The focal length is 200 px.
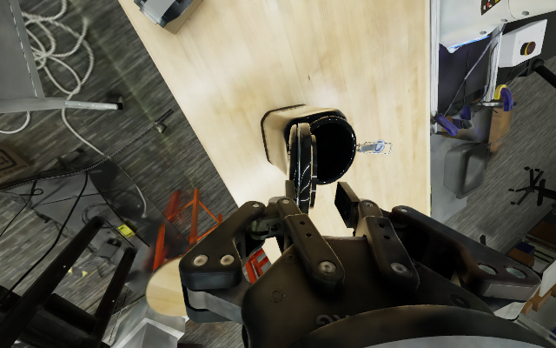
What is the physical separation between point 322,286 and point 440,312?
0.117 feet

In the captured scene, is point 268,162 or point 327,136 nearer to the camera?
point 327,136

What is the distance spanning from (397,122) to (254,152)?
15.68 inches

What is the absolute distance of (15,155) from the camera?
0.979 meters

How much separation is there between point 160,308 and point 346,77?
1.098m

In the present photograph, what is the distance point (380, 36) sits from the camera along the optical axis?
1.430 feet

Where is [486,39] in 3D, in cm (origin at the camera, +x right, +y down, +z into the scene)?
(60.7, -39.2, 57.9)

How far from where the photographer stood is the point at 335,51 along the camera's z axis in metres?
0.413

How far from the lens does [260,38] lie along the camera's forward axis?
0.357m

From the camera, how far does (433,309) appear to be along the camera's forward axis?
36 millimetres

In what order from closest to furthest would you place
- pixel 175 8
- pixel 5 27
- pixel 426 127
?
pixel 175 8 < pixel 426 127 < pixel 5 27

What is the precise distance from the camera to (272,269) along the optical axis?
0.075 meters

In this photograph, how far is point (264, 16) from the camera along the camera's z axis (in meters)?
0.348

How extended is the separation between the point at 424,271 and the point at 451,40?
0.703m

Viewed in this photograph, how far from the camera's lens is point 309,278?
0.071m

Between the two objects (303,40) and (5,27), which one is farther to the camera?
(5,27)

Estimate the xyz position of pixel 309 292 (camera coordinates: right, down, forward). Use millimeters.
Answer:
(11, 40, 66)
